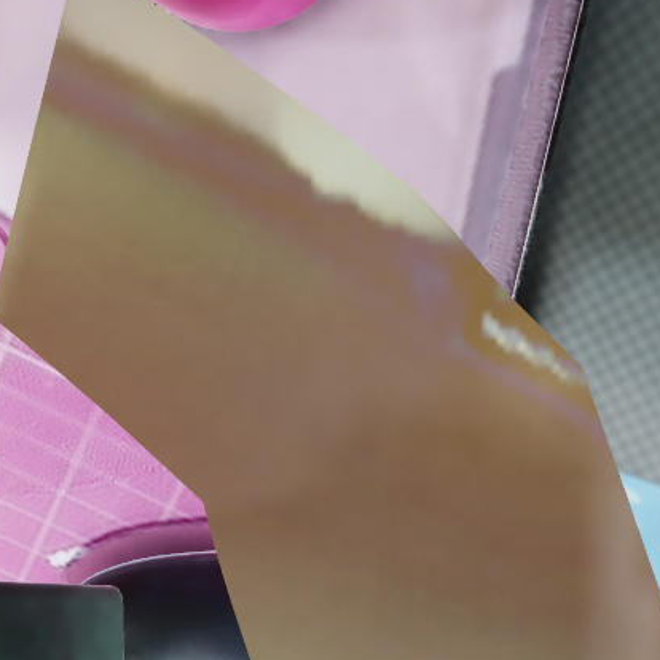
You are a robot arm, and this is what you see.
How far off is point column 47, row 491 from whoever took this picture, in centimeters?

About 21.5 cm

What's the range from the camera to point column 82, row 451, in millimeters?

About 210 mm

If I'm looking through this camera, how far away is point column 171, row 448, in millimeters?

About 77 mm

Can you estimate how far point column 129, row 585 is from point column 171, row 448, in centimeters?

About 13.8 cm

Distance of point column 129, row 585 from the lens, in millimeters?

About 201 mm

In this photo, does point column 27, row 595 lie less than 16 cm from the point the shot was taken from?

Yes

